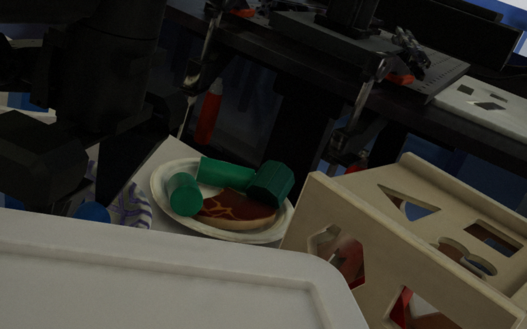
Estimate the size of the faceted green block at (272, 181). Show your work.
Physical size ≈ 4.7 cm
Edge pixels: (260, 202), (283, 163)
Apparent size = √((283 - 260)² + (202 - 163)²) = 45 px
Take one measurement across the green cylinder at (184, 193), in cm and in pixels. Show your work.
Physical size ≈ 2.9 cm
Edge pixels: (169, 201), (199, 187)
Apparent size = √((199 - 169)² + (201 - 187)²) = 33 px
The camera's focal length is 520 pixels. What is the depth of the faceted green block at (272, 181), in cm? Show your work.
Depth = focal length × physical size / apparent size = 520 × 4.7 / 45 = 54.3 cm
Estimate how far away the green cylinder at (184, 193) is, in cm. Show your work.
Depth = focal length × physical size / apparent size = 520 × 2.9 / 33 = 45.7 cm
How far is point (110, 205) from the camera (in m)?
0.442
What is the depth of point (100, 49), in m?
0.305
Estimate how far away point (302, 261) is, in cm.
25.8
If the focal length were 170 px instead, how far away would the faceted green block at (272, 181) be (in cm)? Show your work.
Depth = focal length × physical size / apparent size = 170 × 4.7 / 45 = 17.8 cm
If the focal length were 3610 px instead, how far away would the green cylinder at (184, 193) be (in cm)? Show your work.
Depth = focal length × physical size / apparent size = 3610 × 2.9 / 33 = 317.2 cm
